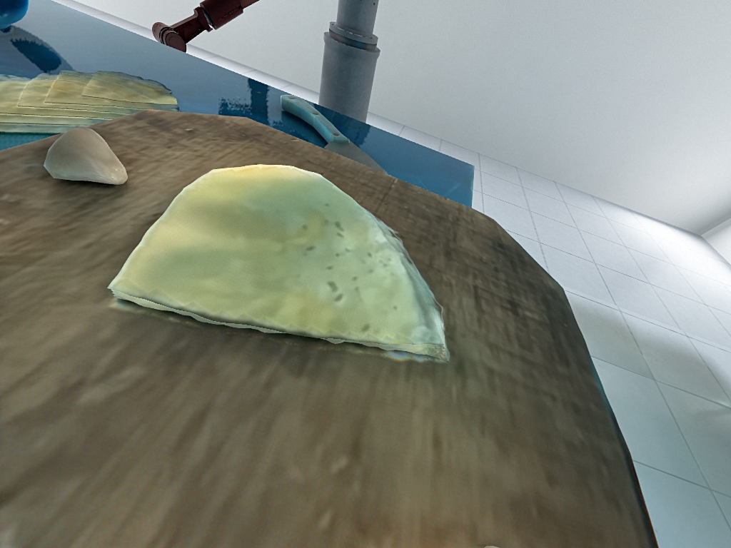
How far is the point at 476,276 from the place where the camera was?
0.09 meters

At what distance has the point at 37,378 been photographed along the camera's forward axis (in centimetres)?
4.1

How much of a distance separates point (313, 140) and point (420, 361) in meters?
0.23

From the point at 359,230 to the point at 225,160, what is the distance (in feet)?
0.19

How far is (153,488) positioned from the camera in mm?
37

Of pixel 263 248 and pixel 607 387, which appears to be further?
pixel 607 387

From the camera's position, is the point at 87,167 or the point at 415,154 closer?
the point at 87,167

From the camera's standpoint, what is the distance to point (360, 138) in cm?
25.9

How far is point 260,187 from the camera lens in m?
0.08

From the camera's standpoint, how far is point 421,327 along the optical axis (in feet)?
0.21

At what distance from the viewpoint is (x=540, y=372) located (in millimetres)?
68

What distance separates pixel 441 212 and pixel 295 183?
62mm

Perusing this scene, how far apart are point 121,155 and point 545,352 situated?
5.75 inches

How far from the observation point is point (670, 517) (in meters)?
0.80

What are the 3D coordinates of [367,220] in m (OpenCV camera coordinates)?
(0.001, -0.019, 0.085)

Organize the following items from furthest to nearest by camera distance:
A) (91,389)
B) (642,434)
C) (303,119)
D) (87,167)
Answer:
(642,434) > (303,119) > (87,167) > (91,389)

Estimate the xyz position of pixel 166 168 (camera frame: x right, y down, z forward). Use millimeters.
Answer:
(-65, -35, 81)
